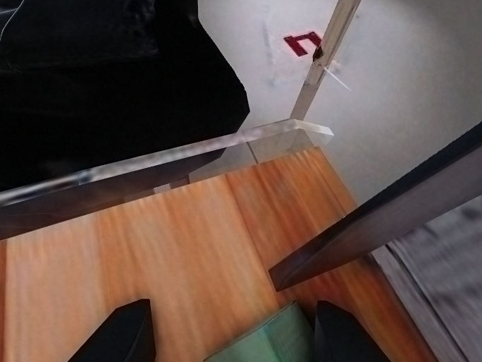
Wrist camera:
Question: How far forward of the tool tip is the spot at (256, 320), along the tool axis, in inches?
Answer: 0.4 inches.

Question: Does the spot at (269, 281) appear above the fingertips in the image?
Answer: Yes.

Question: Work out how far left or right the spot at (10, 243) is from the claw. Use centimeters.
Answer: Left 8.9 centimeters.

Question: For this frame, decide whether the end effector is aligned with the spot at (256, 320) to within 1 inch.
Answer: Yes.

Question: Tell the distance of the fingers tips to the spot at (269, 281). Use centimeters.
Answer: 2.5 centimeters.

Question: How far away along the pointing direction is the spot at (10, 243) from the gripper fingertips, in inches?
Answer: 0.8 inches.

